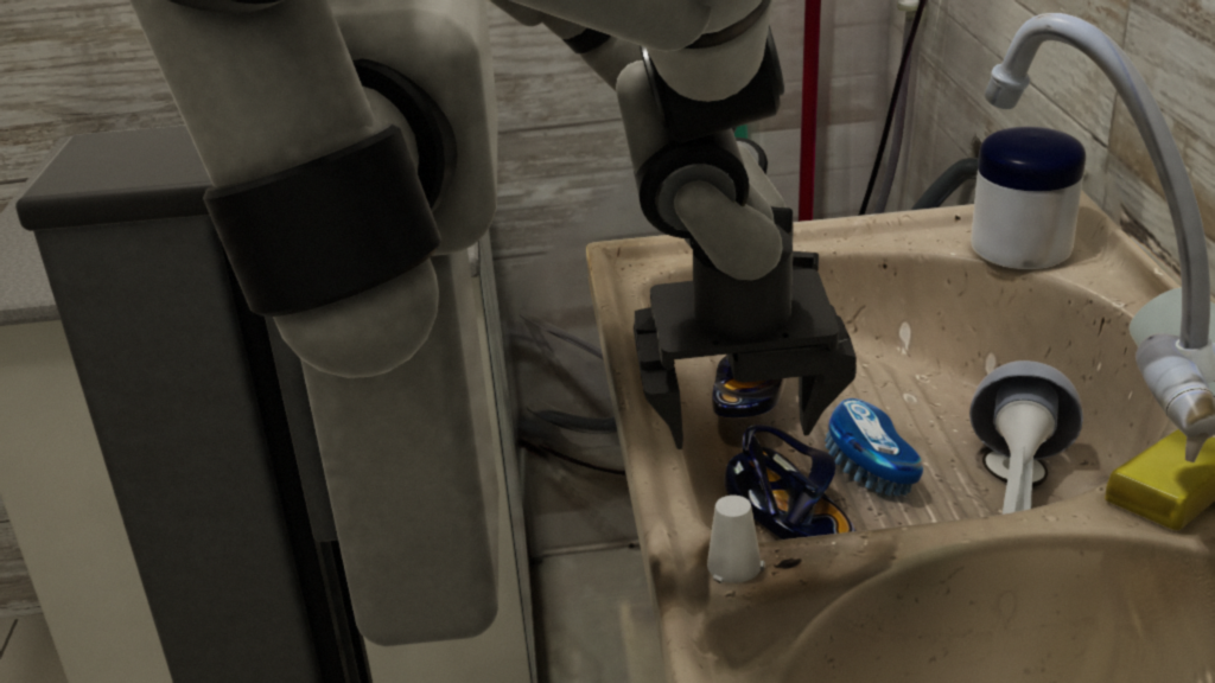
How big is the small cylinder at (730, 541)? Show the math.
True size ≈ 5.8 cm
Opposite edges: (720, 499), (740, 582)
Size in the image = √((740 − 720)² + (582 − 499)²) = 85 px
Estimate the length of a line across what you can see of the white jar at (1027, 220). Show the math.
True size ≈ 9.5 cm
Opposite edges: (973, 215), (1076, 225)
Size in the image = √((1076 − 973)² + (225 − 215)²) = 103 px
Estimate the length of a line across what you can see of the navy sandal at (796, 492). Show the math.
True size ≈ 10.7 cm
Opposite edges: (730, 460), (848, 517)
Size in the image = √((848 − 730)² + (517 − 460)²) = 131 px
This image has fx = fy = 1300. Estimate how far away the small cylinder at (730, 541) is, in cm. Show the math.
Depth = focal length × true size / size in the image = 1300 × 5.8 / 85 = 88.7 cm
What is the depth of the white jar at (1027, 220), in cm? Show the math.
Depth = focal length × true size / size in the image = 1300 × 9.5 / 103 = 119.9 cm
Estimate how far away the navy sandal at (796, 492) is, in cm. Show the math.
Depth = focal length × true size / size in the image = 1300 × 10.7 / 131 = 106.2 cm
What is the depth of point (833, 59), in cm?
196.8
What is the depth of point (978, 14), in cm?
158.4
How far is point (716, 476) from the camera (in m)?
1.07
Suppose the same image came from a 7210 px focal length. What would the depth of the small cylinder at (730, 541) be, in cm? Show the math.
Depth = focal length × true size / size in the image = 7210 × 5.8 / 85 = 492.0 cm
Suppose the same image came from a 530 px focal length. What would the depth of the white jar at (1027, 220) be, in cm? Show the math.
Depth = focal length × true size / size in the image = 530 × 9.5 / 103 = 48.9 cm
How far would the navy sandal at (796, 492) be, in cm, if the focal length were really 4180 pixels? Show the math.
Depth = focal length × true size / size in the image = 4180 × 10.7 / 131 = 341.4 cm
